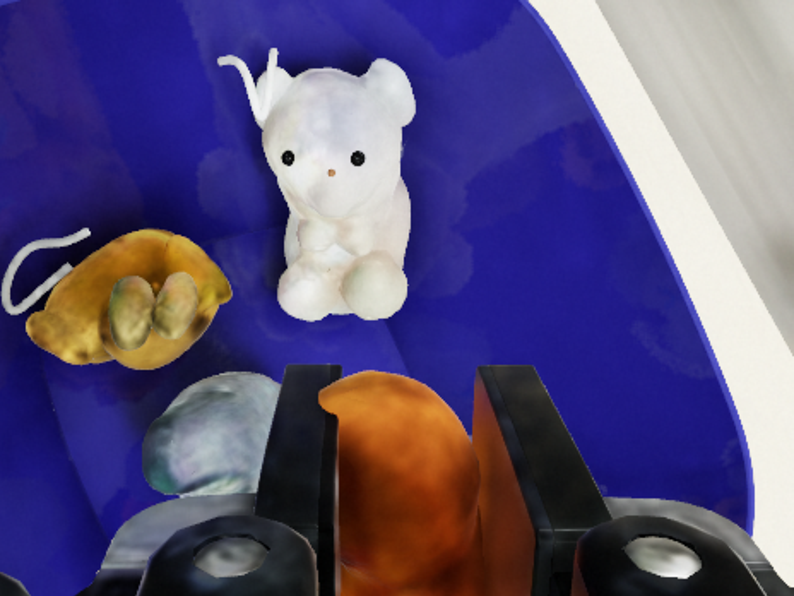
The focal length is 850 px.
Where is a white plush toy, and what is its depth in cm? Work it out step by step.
Location: (324, 166)
Opposite edges: (312, 68), (376, 318)
Apparent size = √((376 - 312)² + (318 - 68)²) = 258 px
Physical size ≈ 7.1 cm
Depth = focal length · physical size / apparent size = 850 · 7.1 / 258 = 23.4 cm
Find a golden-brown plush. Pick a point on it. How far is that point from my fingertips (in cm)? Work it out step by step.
Where the fingertips would meet: at (406, 441), depth ≈ 10.5 cm
Golden-brown plush: at (139, 303), depth ≈ 19.8 cm
Forward = object depth - fingertip depth = 19.8 - 10.5 = 9.3 cm
Right of the fingertips ≈ -5.7 cm
Down from the fingertips ≈ -2.0 cm
Distance = √(forward² + right² + down²) = √(9.3² + (-5.7)² + (-2.0)²) = 11.1 cm
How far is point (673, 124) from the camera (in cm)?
151.8
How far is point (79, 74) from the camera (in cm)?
20.7
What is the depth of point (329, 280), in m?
0.249
